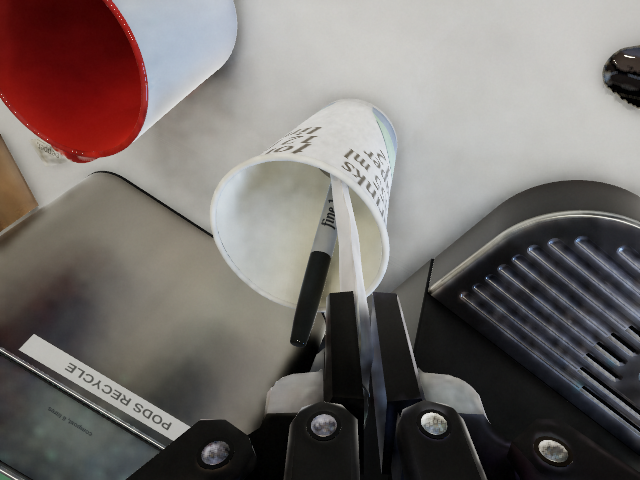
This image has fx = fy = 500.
The point at (386,289): more than 900 mm from the lens or not? Nope.
the camera and the point at (123,347) less than 130 mm apart? Nope.
Compare the point at (262,379) with the point at (383,142): which one is closer to the camera? The point at (383,142).
What's the distance from my viewpoint to the point at (544,254)? 285 mm.
Which would the camera see as farther away: the point at (21,397) or the point at (291,149)? The point at (21,397).
How much is the distance from the point at (262,379) to the point at (21,397)? 142 mm.
